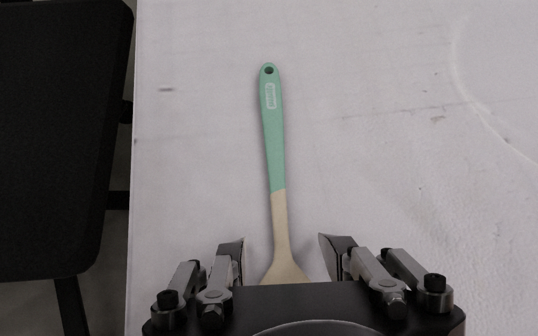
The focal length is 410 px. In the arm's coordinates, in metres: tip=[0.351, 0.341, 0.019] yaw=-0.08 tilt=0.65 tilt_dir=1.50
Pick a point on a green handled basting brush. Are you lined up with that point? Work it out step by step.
Green handled basting brush: at (271, 133)
Spot straight below the gripper: (282, 242)
Error right in the image ≈ -0.002 m
Error up in the image ≈ 0.073 m
Image right, in the arm's axes = (cos(yaw), sin(yaw)) = (cos(-0.08), sin(-0.08)) = (0.997, -0.080)
Image up, in the arm's axes = (-sin(yaw), cos(yaw)) = (0.080, 0.997)
Move = error right * image right + error up * image up = -0.002 * (0.997, -0.080) + 0.073 * (0.080, 0.997) = (0.004, 0.073) m
Goal = tip + move = (0.351, 0.341) + (0.004, 0.073) = (0.355, 0.414) m
Distance to move = sqrt(0.004^2 + 0.073^2) = 0.073 m
Lined up (within 0.02 m)? 0.073 >= 0.02, so no
